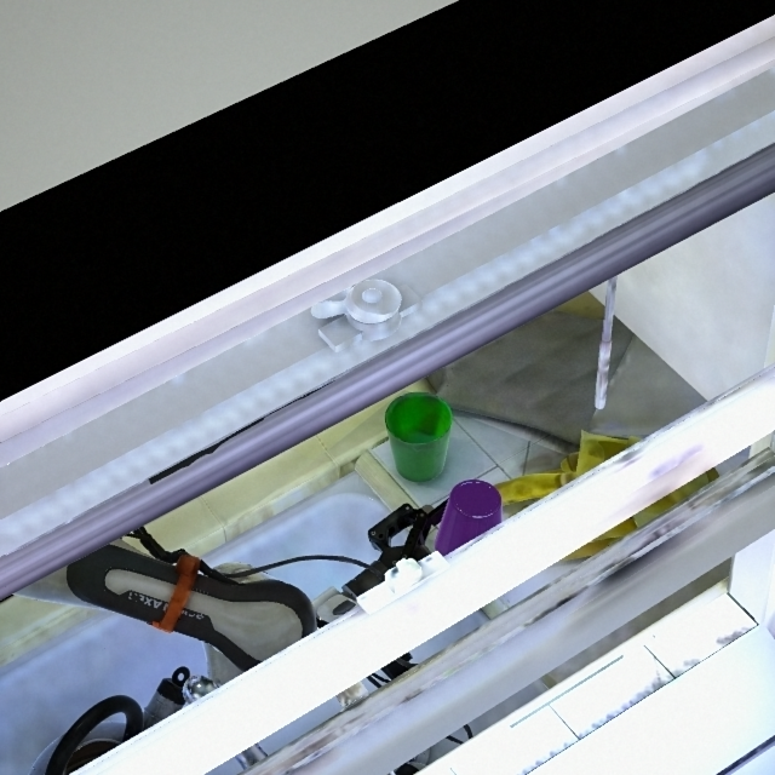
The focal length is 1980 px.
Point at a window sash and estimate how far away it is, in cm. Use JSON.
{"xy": [63, 481], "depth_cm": 107.7}
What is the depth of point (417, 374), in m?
1.300
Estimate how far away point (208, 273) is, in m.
0.898
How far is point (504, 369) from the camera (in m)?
2.372
